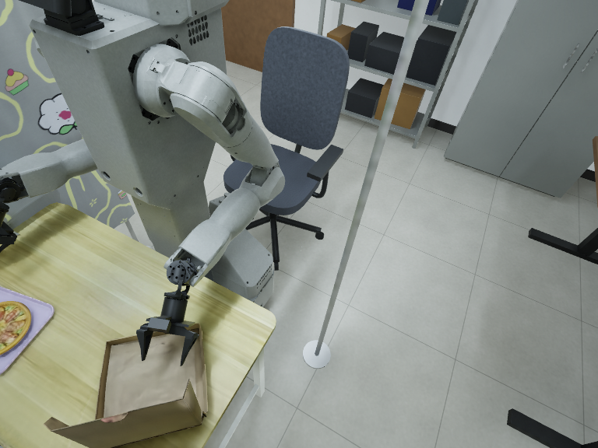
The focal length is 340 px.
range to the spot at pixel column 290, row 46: 165 cm
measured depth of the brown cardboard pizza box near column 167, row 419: 72 cm
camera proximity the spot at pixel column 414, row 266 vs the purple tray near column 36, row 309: the purple tray near column 36, row 309
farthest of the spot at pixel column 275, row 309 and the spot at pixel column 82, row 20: the spot at pixel column 275, row 309
